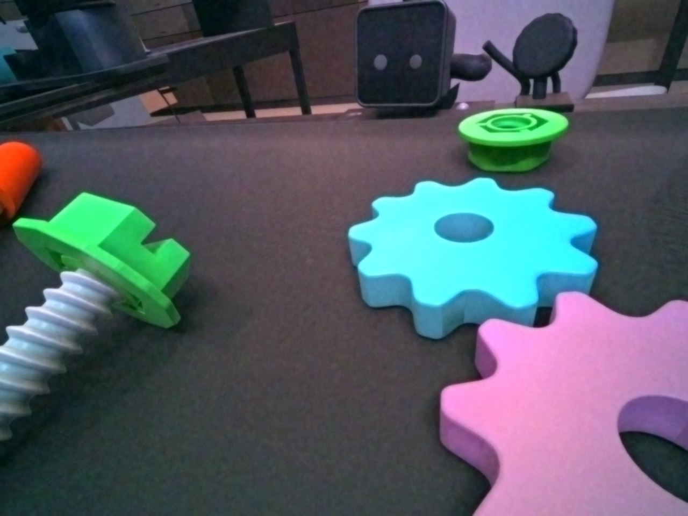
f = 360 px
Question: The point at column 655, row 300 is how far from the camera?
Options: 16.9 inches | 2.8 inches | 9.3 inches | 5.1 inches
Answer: 2.8 inches

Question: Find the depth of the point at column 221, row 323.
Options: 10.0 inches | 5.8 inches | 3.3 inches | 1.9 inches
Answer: 3.3 inches

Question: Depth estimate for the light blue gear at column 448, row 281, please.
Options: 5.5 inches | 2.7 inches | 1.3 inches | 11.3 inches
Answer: 2.7 inches

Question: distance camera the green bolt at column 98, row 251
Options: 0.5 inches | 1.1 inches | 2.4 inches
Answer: 2.4 inches

